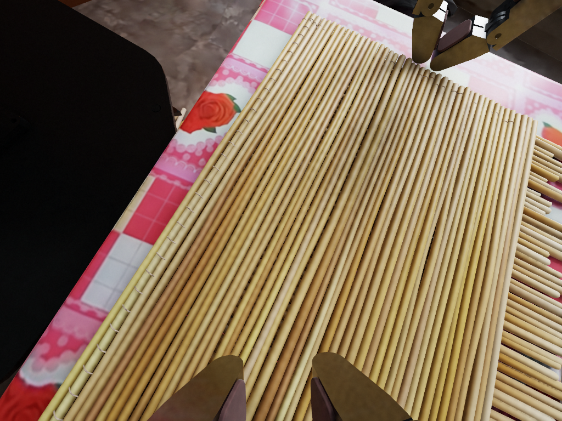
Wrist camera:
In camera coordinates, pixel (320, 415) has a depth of 10.6 cm.
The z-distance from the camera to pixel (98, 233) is 24.6 cm.
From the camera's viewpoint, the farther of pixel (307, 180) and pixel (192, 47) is pixel (192, 47).
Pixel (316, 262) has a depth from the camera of 19.4 cm.
